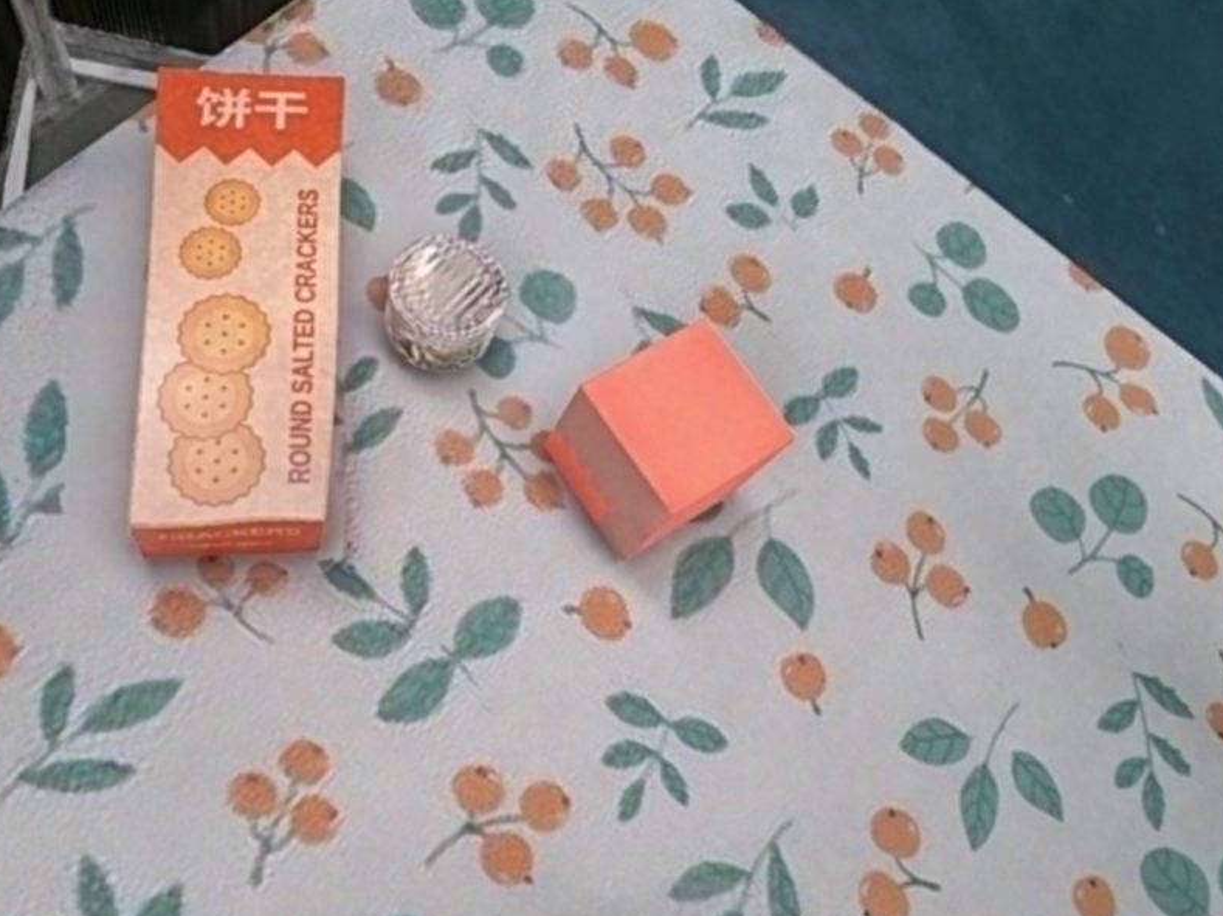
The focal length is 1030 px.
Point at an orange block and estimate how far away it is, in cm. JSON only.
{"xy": [628, 462], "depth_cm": 43.1}
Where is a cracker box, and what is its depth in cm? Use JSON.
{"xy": [268, 341], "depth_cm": 43.5}
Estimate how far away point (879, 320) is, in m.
0.562
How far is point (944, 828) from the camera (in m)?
0.469
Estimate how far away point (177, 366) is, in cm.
42.1
